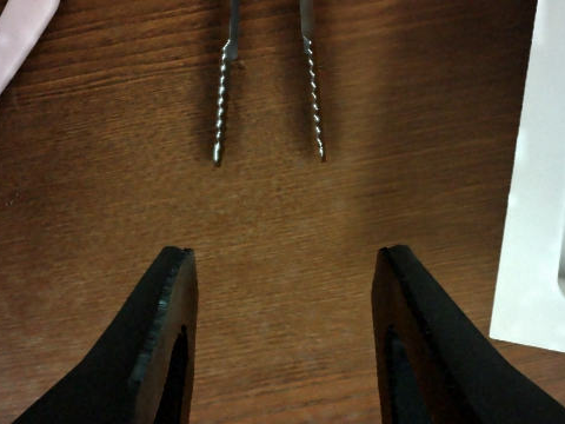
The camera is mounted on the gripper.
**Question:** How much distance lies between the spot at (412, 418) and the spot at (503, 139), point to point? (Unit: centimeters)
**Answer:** roughly 17 cm

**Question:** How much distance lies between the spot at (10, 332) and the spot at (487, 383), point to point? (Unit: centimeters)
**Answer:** roughly 23 cm

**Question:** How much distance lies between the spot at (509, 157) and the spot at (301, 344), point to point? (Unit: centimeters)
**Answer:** roughly 11 cm

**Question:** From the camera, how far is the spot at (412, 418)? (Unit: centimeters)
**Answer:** roughly 9 cm

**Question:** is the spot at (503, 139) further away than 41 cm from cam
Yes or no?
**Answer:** no

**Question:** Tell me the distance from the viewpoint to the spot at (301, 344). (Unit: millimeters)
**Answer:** roughly 233 mm

